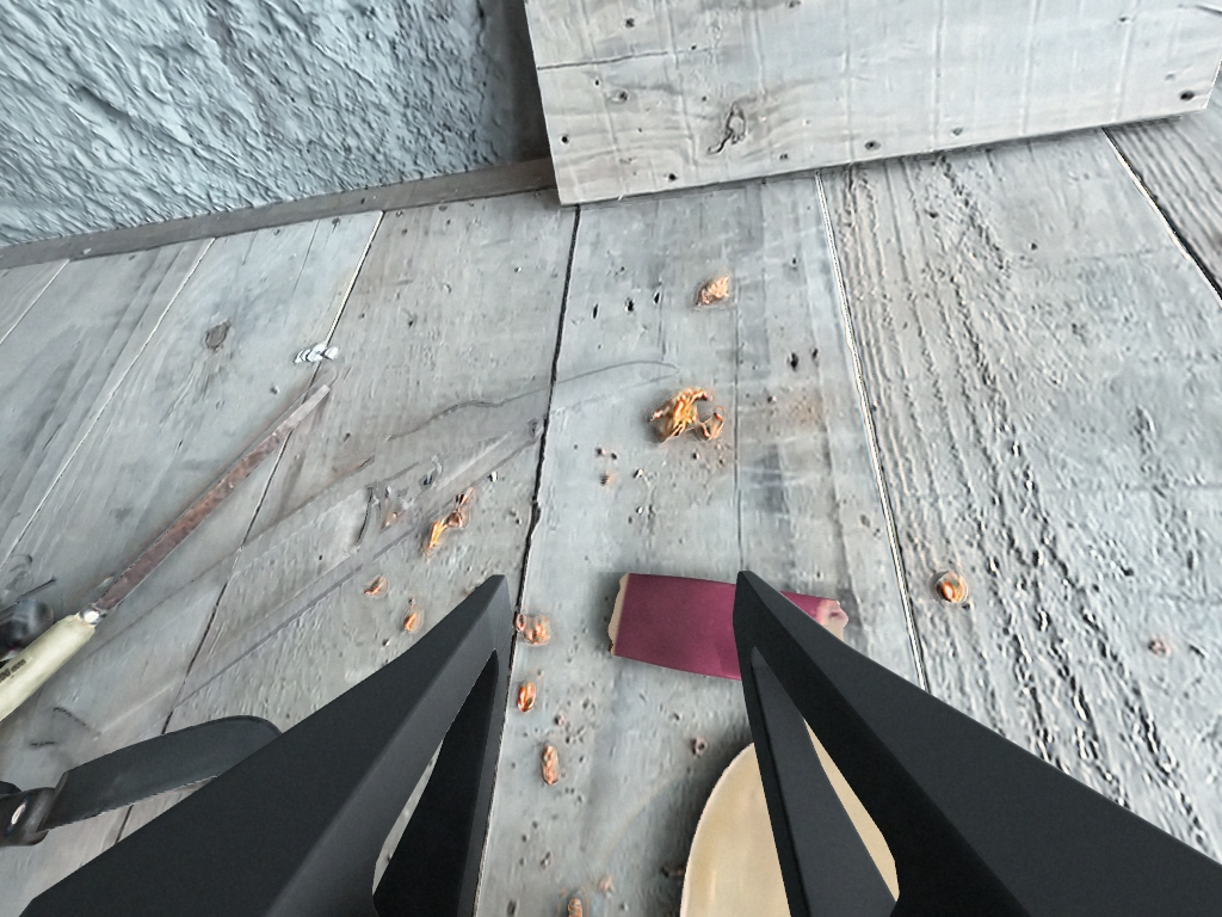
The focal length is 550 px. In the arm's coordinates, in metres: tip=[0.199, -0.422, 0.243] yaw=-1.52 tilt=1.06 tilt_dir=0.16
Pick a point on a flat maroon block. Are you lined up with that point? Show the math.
Flat maroon block: at (647, 634)
Going straight down, the gripper lands at: (691, 711)
Gap right in the image ≈ -0.017 m
Gap up in the image ≈ 0.034 m
Image right, in the arm's axes = (cos(yaw), sin(yaw)) = (cos(-1.52), sin(-1.52)) = (0.051, -0.999)
Image up, in the arm's axes = (-sin(yaw), cos(yaw)) = (0.999, 0.051)
Move = gap right * image right + gap up * image up = -0.017 * (0.051, -0.999) + 0.034 * (0.999, 0.051) = (0.033, 0.019) m
New position = tip + move = (0.199, -0.422) + (0.033, 0.019) = (0.232, -0.403) m
Length of the move = sqrt(0.033^2 + 0.019^2) = 0.038 m
Lined up (within 0.02 m)? 0.038 >= 0.02, so no
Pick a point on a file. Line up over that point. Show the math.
File: at (18, 675)
Going straight down, the gripper lands at: (691, 711)
Gap right in the image ≈ -0.394 m
Gap up in the image ≈ 0.031 m
Image right, in the arm's axes = (cos(yaw), sin(yaw)) = (cos(-1.52), sin(-1.52)) = (0.051, -0.999)
Image up, in the arm's axes = (-sin(yaw), cos(yaw)) = (0.999, 0.051)
Move = gap right * image right + gap up * image up = -0.394 * (0.051, -0.999) + 0.031 * (0.999, 0.051) = (0.011, 0.395) m
New position = tip + move = (0.199, -0.422) + (0.011, 0.395) = (0.210, -0.027) m
Length of the move = sqrt(0.011^2 + 0.395^2) = 0.395 m
Lined up already (within 0.02 m)? 0.395 >= 0.02, so no
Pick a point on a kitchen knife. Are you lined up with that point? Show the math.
Kitchen knife: at (122, 779)
Going straight down, the gripper lands at: (691, 711)
Gap right in the image ≈ -0.198 m
Gap up in the image ≈ -0.028 m
Image right, in the arm's axes = (cos(yaw), sin(yaw)) = (cos(-1.52), sin(-1.52)) = (0.051, -0.999)
Image up, in the arm's axes = (-sin(yaw), cos(yaw)) = (0.999, 0.051)
Move = gap right * image right + gap up * image up = -0.198 * (0.051, -0.999) + (-0.028) * (0.999, 0.051) = (-0.038, 0.196) m
New position = tip + move = (0.199, -0.422) + (-0.038, 0.196) = (0.161, -0.226) m
Length of the move = sqrt((-0.038)^2 + 0.196^2) = 0.200 m
Lined up (within 0.02 m)? 0.200 >= 0.02, so no
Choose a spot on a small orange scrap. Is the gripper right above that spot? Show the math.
Small orange scrap: at (685, 399)
Going straight down, the gripper lands at: (691, 711)
Gap right in the image ≈ 0.013 m
Gap up in the image ≈ 0.180 m
Image right, in the arm's axes = (cos(yaw), sin(yaw)) = (cos(-1.52), sin(-1.52)) = (0.051, -0.999)
Image up, in the arm's axes = (-sin(yaw), cos(yaw)) = (0.999, 0.051)
Move = gap right * image right + gap up * image up = 0.013 * (0.051, -0.999) + 0.180 * (0.999, 0.051) = (0.180, -0.004) m
New position = tip + move = (0.199, -0.422) + (0.180, -0.004) = (0.379, -0.426) m
Length of the move = sqrt(0.180^2 + (-0.004)^2) = 0.180 m
Lined up (within 0.02 m)? 0.180 >= 0.02, so no
